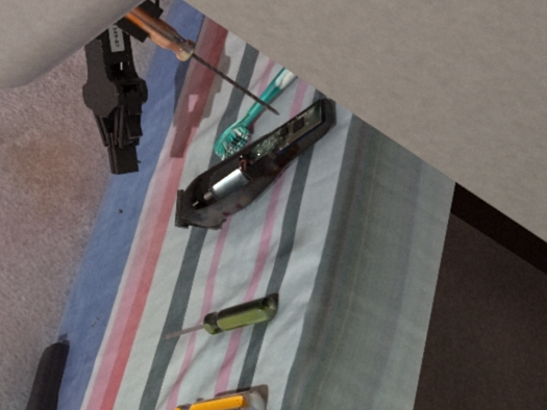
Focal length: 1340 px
How far does the surface at (x=364, y=22) lie from the point of view of this shot?
(A) 2.29 metres (B) 1.12 metres (C) 4.68 metres (D) 0.55 metres
D
Which of the orange screwdriver near (x=139, y=16) and the black clipper cover near (x=47, y=365) is at the greater distance from the camera?
(A) the black clipper cover (B) the orange screwdriver
A
Depth of the black hair clipper near (x=254, y=168) from the viewer?
(A) 4.20 metres (B) 0.97 metres (C) 8.74 metres (D) 2.02 metres
B
Please tell me the depth of the surface at (x=298, y=153) as seen from the camera.
(A) 0.63 metres (B) 0.94 metres (C) 0.42 metres (D) 0.28 metres
B
Which has more distance from the camera: the surface at (x=382, y=339) or the surface at (x=15, y=39)?
(A) the surface at (x=15, y=39) (B) the surface at (x=382, y=339)
B
How far does the camera sit from the surface at (x=184, y=280)?
(A) 1.00 metres (B) 1.57 metres
A
